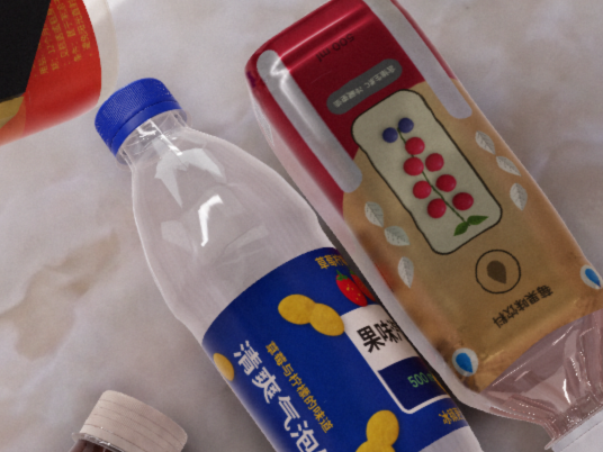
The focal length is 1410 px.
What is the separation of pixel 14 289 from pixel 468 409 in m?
0.176

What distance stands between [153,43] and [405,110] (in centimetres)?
13.4

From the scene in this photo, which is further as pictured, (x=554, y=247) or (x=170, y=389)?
(x=170, y=389)

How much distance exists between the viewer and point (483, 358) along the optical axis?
1.475 feet

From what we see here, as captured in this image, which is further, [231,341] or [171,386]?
[171,386]

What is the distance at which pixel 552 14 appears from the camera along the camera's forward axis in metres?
0.548

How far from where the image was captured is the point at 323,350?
1.488ft

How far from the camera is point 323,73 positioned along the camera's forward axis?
477 mm

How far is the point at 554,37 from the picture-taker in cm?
54.5

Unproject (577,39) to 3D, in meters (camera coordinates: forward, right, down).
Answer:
(0.544, 0.107, -0.072)

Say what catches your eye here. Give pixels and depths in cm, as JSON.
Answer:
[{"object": "red gold plastic bottle", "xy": [438, 211], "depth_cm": 46.2}]

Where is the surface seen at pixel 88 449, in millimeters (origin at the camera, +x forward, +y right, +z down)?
(477, -72, 75)

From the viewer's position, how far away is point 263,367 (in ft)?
1.506

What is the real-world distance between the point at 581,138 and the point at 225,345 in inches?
6.39

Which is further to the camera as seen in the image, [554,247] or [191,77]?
[191,77]

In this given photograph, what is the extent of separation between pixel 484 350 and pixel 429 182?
58mm

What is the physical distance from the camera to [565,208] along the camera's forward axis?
52.4 centimetres

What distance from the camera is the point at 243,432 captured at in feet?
1.670
